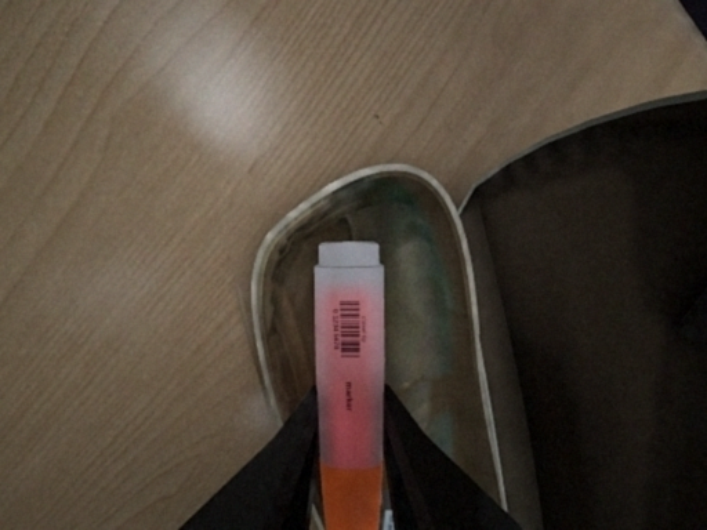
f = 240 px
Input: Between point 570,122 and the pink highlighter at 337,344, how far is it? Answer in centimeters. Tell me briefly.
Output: Measured in 3D, the distance from the pink highlighter at 337,344 to point 570,122 is 18.3 cm.
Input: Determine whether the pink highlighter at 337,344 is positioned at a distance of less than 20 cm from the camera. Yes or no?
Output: Yes.
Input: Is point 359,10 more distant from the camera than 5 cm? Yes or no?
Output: Yes.
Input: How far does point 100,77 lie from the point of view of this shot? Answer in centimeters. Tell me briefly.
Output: Looking through the camera, point 100,77 is about 10.0 cm away.
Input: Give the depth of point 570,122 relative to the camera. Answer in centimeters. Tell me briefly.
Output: Point 570,122 has a depth from the camera of 14.1 cm.
